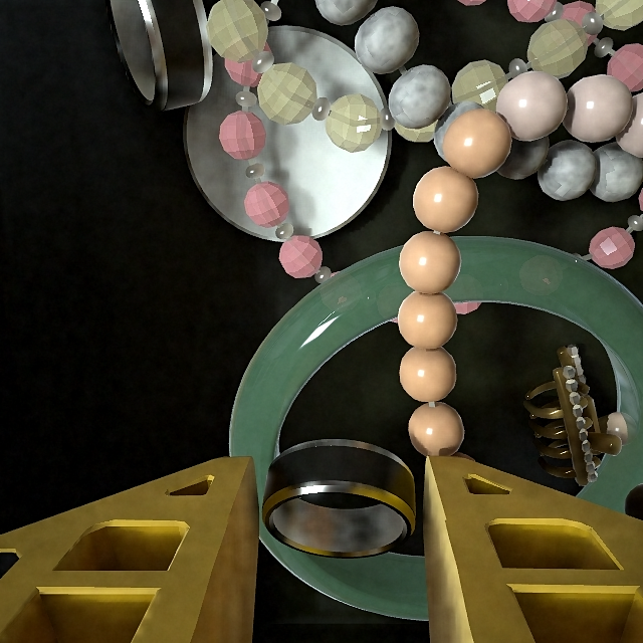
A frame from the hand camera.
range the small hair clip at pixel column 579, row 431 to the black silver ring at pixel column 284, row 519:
0.050 meters.
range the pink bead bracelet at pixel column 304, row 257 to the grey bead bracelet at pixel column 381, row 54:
0.032 meters.
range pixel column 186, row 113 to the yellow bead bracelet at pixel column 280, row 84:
0.023 meters.
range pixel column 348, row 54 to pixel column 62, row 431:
0.083 meters.
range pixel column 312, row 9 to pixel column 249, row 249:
0.038 meters.
